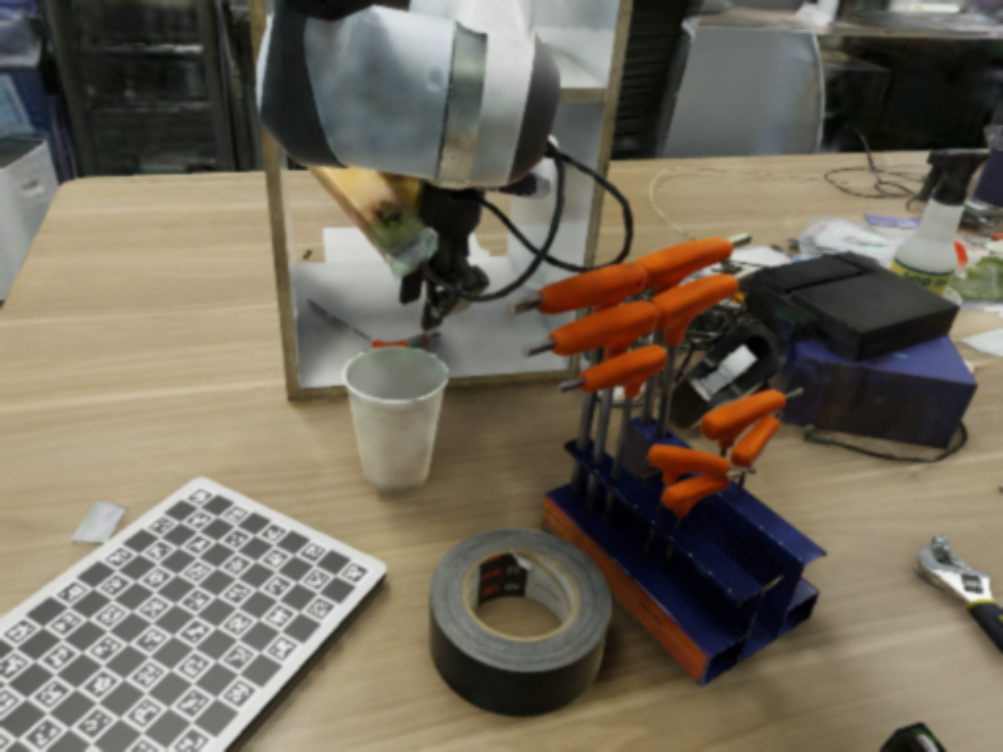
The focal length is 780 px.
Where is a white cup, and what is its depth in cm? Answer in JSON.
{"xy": [396, 390], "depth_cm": 71.4}
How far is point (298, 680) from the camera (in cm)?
52.9
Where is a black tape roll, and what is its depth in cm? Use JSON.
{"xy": [502, 566], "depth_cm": 58.6}
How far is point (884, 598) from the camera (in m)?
0.633
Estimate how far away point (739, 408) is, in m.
0.568
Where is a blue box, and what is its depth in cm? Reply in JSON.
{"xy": [919, 396], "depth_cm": 78.0}
